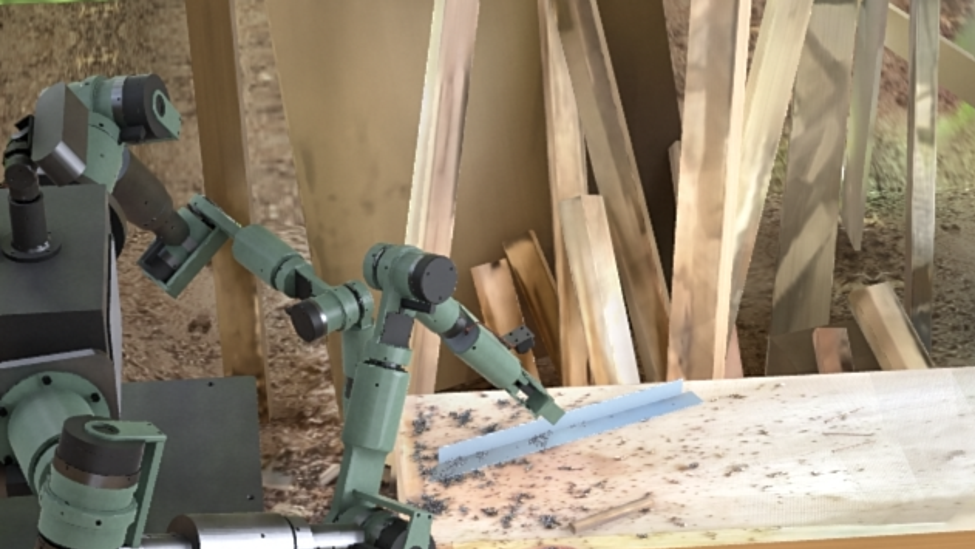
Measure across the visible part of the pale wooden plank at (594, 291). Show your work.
Actual size ≈ 7.1 cm
Opposite edges: (576, 295), (620, 286)
Apparent size = √((620 - 576)² + (295 - 286)²) = 45 px
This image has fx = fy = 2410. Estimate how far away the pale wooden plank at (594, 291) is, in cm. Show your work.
Depth = focal length × actual size / apparent size = 2410 × 7.1 / 45 = 380.2 cm
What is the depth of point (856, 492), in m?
2.97
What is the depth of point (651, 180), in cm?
397.9
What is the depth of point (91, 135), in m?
3.01
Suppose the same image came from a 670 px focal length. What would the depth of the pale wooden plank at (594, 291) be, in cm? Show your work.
Depth = focal length × actual size / apparent size = 670 × 7.1 / 45 = 105.7 cm
